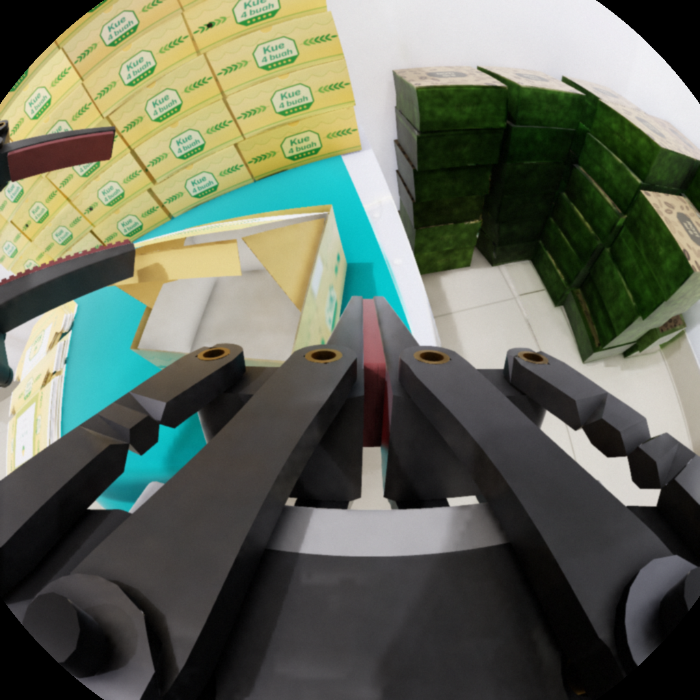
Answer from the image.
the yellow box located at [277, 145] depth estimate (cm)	31
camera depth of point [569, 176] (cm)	37
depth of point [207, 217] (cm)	34
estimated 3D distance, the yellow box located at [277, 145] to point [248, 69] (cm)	12
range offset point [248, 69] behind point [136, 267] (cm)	9
